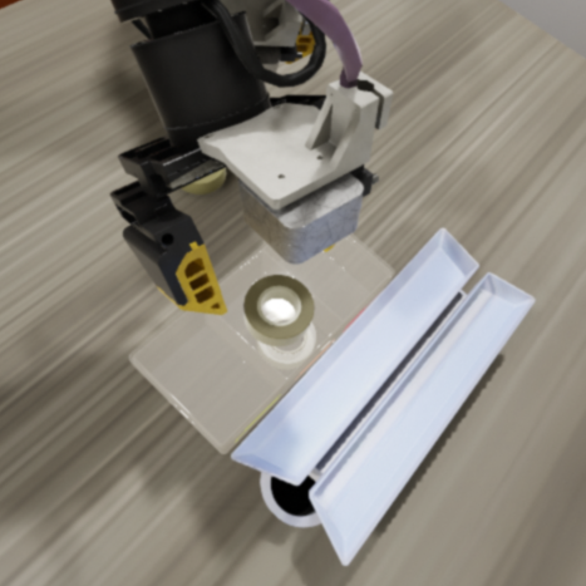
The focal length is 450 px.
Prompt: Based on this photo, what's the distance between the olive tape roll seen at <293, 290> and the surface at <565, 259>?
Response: About 33.7 cm apart.

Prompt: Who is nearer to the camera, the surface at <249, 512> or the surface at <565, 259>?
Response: The closer one is the surface at <249, 512>.

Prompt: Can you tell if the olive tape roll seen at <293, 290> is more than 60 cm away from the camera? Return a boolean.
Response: False

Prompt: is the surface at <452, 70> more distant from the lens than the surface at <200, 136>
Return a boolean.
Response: True

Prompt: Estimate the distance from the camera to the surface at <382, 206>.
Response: 49.8 cm.

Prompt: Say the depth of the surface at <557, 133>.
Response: The depth is 58.1 cm.

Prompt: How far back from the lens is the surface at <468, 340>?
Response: Maybe 37.3 cm.

